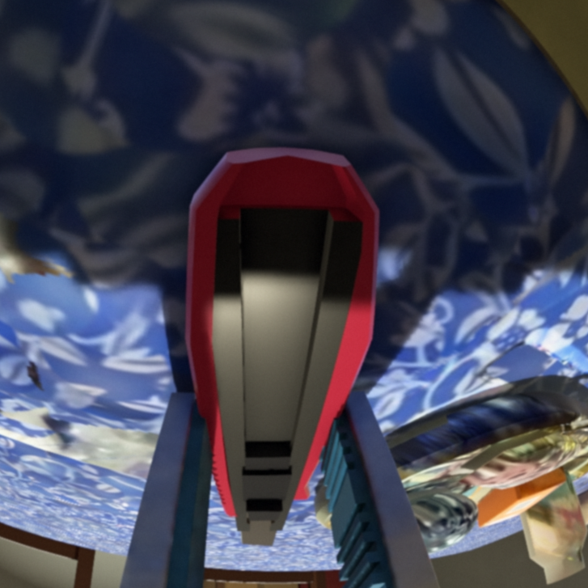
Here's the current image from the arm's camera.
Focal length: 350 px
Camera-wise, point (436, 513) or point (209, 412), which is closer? point (209, 412)
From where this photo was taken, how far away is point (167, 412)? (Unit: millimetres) 69 mm
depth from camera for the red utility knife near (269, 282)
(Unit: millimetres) 55 mm
